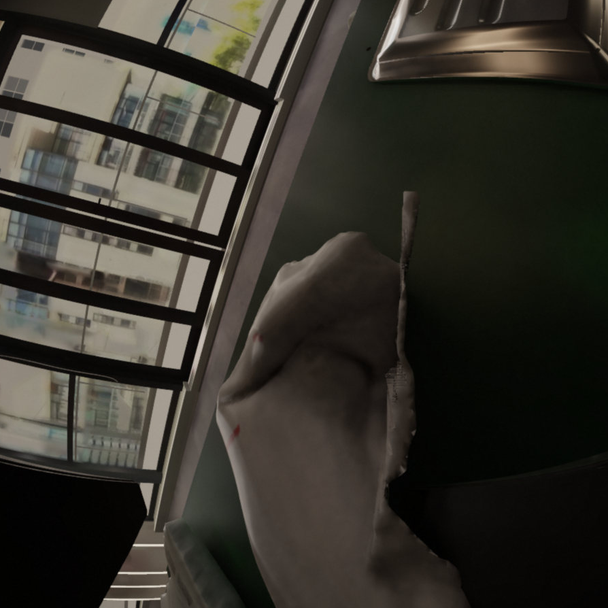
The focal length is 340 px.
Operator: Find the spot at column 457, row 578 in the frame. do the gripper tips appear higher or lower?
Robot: Higher
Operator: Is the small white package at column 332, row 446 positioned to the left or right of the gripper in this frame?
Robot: Right
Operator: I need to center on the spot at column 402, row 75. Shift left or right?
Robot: Right
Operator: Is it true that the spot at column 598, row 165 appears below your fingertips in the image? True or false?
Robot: False
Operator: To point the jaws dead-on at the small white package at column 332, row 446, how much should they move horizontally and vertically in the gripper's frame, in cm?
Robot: 2.1 centimeters right, 1.3 centimeters down
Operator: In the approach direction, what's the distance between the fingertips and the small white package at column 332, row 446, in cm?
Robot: 4.5 centimeters
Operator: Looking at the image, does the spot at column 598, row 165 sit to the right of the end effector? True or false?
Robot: True
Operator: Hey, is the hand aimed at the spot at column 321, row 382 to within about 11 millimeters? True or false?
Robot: False
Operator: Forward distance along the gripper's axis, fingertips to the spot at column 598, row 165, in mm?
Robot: 57 millimeters
